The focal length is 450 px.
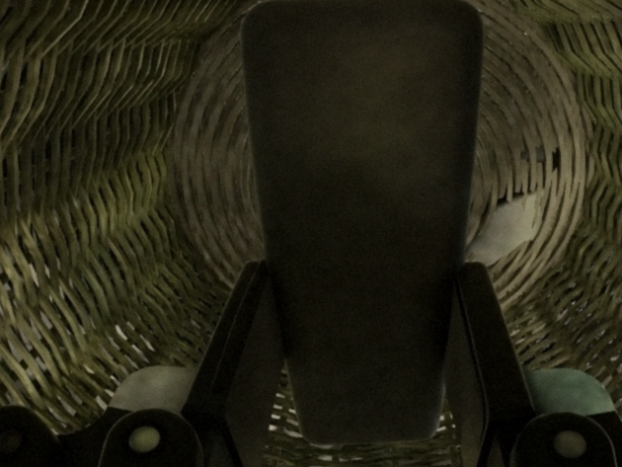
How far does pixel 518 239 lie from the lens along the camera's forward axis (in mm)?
178

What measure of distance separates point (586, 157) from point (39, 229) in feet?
0.667

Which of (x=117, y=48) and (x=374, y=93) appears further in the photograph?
(x=117, y=48)

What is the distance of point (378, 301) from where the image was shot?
0.080 m

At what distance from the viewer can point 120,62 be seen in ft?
0.400

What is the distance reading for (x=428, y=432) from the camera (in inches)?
4.05

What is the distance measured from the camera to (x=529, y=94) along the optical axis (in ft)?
0.498

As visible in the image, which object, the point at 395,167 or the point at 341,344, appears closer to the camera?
the point at 395,167

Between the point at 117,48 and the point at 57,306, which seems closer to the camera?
the point at 117,48

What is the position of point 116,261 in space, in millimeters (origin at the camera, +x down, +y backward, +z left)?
(12, -169, 77)

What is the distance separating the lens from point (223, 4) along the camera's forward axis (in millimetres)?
136

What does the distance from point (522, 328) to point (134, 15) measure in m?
0.196

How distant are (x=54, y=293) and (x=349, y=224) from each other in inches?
4.53

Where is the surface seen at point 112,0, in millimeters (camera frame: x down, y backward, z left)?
(-52, -90, 49)

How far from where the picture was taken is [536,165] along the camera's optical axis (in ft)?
0.535

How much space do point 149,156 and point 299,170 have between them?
0.125m

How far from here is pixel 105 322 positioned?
0.159m

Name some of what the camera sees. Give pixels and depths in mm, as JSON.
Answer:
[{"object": "dark case", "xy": [372, 85], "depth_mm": 59}]
